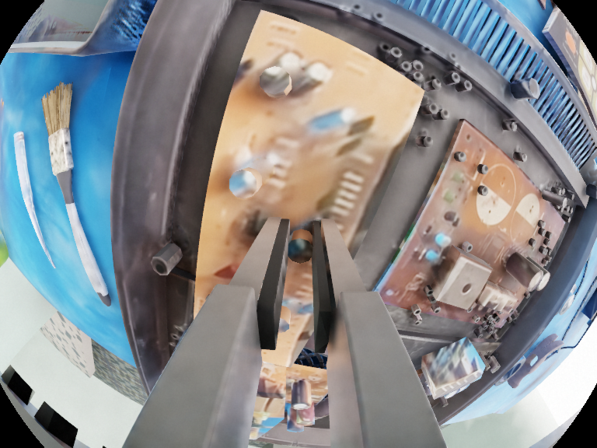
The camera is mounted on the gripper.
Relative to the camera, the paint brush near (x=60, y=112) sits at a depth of 82 mm.
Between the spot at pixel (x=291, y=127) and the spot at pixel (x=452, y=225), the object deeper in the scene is the spot at pixel (x=452, y=225).
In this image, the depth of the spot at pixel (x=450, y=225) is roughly 97 mm.
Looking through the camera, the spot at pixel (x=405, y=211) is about 99 mm away.
